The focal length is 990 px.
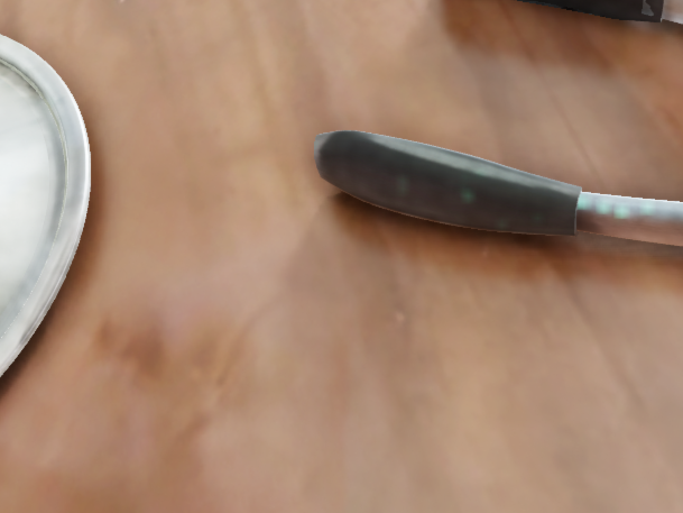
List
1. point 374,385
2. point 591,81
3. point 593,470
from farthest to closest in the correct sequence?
point 591,81 > point 374,385 > point 593,470

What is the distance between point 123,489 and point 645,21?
20.3 centimetres

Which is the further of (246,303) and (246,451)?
(246,303)

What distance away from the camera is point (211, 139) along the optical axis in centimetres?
31.1

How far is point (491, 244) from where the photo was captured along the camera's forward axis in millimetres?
271

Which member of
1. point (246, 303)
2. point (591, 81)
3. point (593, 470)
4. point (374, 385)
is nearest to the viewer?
point (593, 470)

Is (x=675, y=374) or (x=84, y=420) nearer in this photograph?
(x=675, y=374)

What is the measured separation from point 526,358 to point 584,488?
0.036 m

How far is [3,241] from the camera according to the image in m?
0.295

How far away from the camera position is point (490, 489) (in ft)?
0.767

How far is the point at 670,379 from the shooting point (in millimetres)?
240

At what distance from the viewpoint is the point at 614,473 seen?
231 millimetres

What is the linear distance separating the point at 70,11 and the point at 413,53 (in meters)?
0.132

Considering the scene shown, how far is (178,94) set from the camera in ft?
1.066

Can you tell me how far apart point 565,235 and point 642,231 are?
0.063 feet

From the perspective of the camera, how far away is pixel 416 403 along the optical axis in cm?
24.9

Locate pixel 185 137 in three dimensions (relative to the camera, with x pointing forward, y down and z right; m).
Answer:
(0.314, -0.038, -0.049)

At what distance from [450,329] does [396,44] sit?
4.17 inches

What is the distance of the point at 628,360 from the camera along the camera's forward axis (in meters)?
0.245

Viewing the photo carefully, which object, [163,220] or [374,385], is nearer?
[374,385]

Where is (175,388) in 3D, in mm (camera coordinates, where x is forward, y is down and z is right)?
(264, 35, -44)

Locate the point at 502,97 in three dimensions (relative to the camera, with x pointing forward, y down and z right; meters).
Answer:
(0.298, -0.048, 0.048)

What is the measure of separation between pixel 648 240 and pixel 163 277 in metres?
0.133
